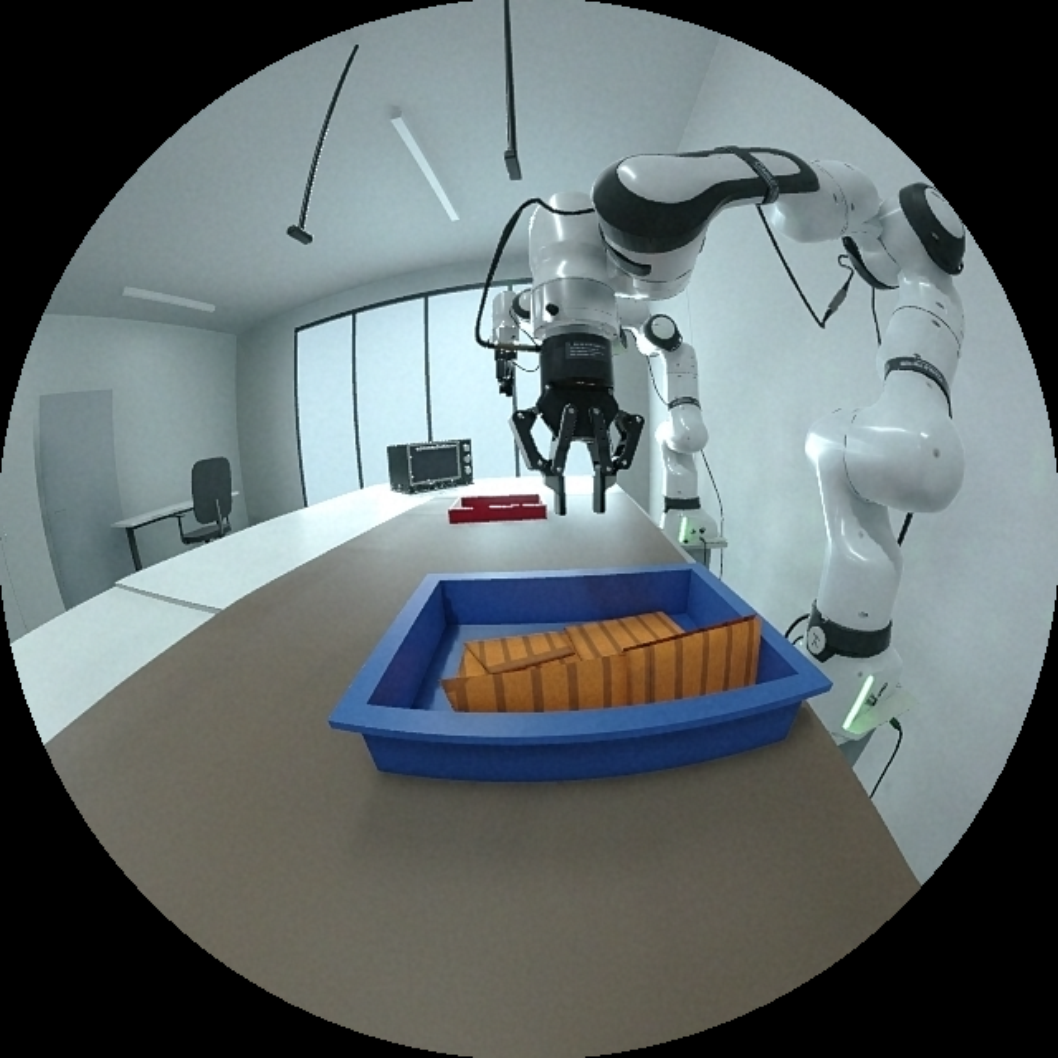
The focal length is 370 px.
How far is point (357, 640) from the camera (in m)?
0.427
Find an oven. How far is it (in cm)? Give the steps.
Location: (457, 467)
Edges: (388, 471), (472, 463)
Size in pixels = sqrt((472 - 388)**2 + (471 - 463)**2) = 84 px
Real size ~ 42.5 cm
Depth = focal length * real size / size in pixels = 370 * 42.5 / 84 = 187.2 cm
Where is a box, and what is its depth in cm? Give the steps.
Location: (491, 513)
Edges: (448, 510), (547, 505)
Size in pixels = sqrt((547 - 448)**2 + (510 - 505)**2) = 99 px
Real size ~ 28.0 cm
Depth = focal length * real size / size in pixels = 370 * 28.0 / 99 = 104.6 cm
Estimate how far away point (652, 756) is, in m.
0.220
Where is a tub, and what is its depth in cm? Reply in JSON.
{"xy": [414, 719], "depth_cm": 20.9}
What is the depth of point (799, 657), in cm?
23.2
